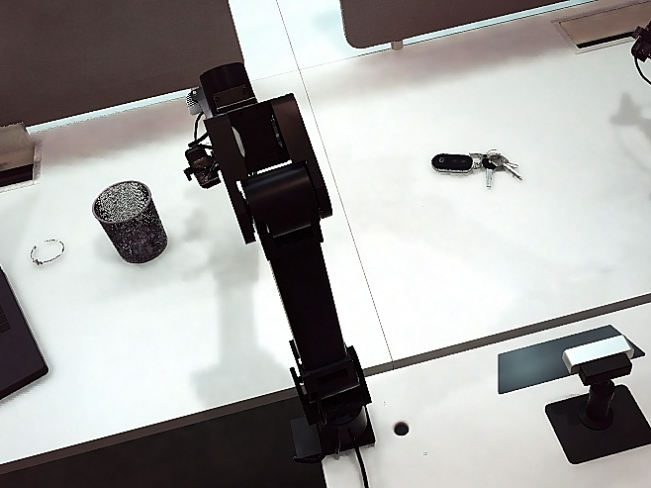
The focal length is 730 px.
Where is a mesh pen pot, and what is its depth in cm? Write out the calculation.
Position in the image: (149, 244)
Edge pixels: (110, 185), (157, 256)
Span in the image = sqrt((157 - 110)^2 + (256 - 185)^2) = 85 px
Real span: about 12.9 cm
Depth = focal length * real span / span in the image = 730 * 12.9 / 85 = 110.8 cm
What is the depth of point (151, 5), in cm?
125.3
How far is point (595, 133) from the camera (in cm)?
122.4
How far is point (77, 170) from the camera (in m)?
1.31
